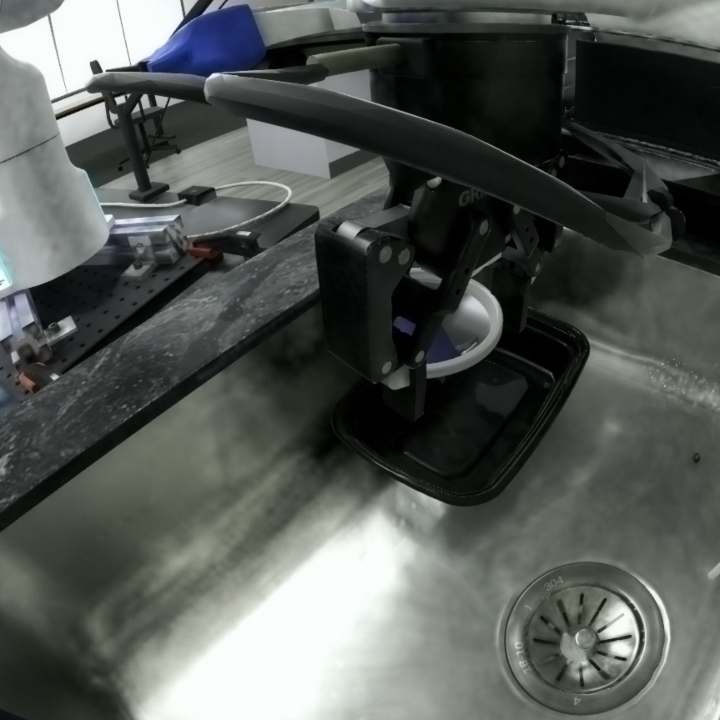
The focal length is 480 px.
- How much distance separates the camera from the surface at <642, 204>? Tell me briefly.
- 0.093 m or so.
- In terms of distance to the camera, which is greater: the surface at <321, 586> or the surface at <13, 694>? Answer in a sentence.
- The surface at <321, 586> is further.
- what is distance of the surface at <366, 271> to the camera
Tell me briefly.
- Approximately 0.149 m.
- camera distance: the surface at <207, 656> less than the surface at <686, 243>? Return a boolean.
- True
